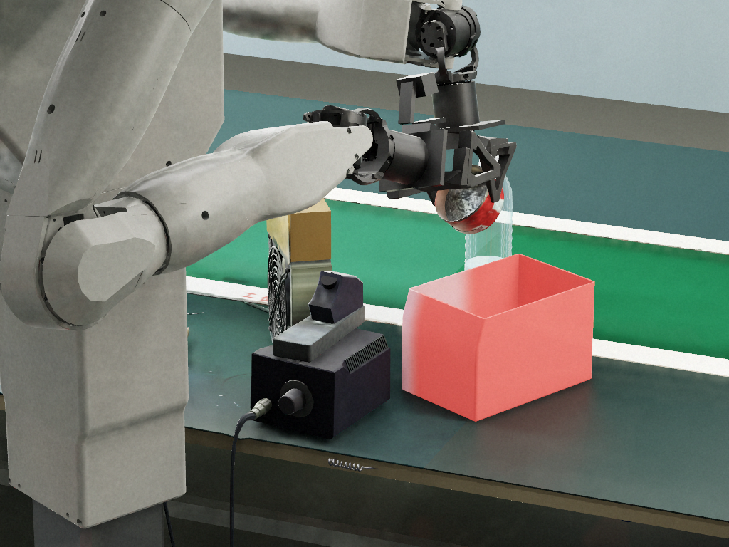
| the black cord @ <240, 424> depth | 3.3 m |
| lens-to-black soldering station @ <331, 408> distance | 3.3 m |
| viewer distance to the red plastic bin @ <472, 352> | 3.3 m |
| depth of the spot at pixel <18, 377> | 3.2 m |
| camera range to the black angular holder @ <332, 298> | 3.4 m |
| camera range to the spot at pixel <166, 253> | 2.8 m |
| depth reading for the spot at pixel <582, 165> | 4.3 m |
